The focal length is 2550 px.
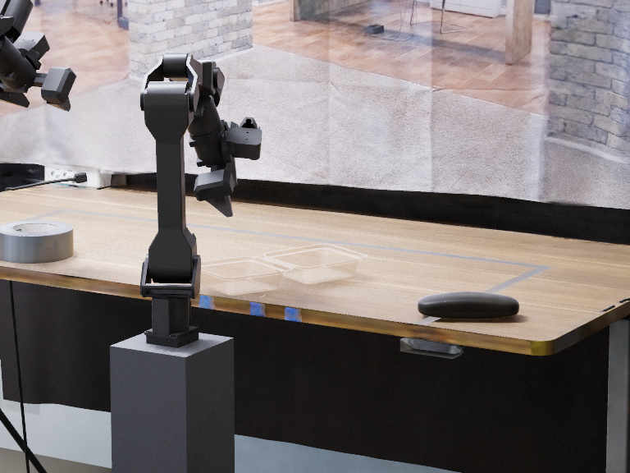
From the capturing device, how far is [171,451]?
3.94 meters

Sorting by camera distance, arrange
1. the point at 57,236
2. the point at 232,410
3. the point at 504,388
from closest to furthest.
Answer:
the point at 232,410 < the point at 57,236 < the point at 504,388

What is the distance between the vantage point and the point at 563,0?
4635 millimetres

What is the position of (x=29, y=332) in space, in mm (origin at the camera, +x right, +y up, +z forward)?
(-609, -204, 5439)

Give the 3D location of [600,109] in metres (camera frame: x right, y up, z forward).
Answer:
(0.518, 0.230, 4.639)

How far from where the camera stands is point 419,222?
487.8 centimetres

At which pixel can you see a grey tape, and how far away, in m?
(15, 245), 4.524 m

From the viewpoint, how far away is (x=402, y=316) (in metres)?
4.14

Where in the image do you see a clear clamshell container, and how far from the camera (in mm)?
(311, 270), 4344 mm

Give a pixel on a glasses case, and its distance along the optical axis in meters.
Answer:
[495,306], 4.102 meters

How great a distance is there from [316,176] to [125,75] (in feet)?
1.53

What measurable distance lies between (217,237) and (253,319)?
46.5cm

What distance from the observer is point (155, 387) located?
3.93 m

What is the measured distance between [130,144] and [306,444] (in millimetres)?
704

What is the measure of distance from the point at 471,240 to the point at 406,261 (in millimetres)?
222

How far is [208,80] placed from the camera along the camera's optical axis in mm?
4115

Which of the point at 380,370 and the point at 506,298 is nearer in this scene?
the point at 506,298

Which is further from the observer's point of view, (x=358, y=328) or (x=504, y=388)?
(x=504, y=388)

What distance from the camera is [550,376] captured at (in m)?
4.85

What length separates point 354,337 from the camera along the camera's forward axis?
5060 mm
